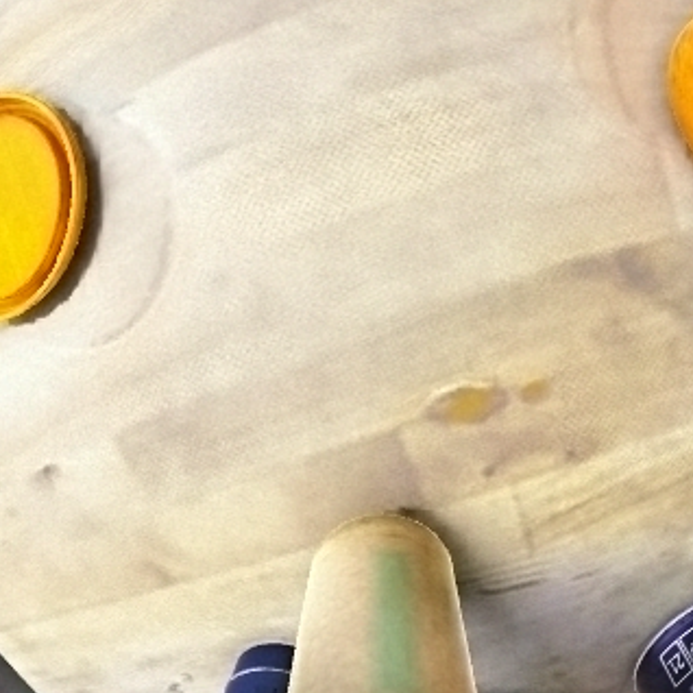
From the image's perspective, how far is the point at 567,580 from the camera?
17.2 cm

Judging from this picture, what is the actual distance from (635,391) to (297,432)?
0.373 ft

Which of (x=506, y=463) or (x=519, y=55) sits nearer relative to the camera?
(x=519, y=55)

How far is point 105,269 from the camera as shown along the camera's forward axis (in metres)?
0.16

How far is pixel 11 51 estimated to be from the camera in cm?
13.9

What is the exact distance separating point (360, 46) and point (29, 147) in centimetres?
10.6

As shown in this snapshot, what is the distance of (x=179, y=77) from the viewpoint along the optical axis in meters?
0.14

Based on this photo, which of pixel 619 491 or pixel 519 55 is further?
pixel 619 491

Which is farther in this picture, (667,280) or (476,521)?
(476,521)

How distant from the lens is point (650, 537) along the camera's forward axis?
0.17 meters

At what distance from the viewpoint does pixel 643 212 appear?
14.0cm

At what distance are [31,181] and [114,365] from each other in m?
0.07

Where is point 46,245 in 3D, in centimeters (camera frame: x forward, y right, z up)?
(14.8, -9.6, 3.8)

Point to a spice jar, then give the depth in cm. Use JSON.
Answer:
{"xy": [395, 619], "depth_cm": 10.2}

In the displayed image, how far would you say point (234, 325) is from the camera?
15.8 cm

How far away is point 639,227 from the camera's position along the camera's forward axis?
141 millimetres

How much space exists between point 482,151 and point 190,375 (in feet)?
0.37

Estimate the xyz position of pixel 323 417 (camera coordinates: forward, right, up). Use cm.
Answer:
(16.3, -0.7, -2.3)
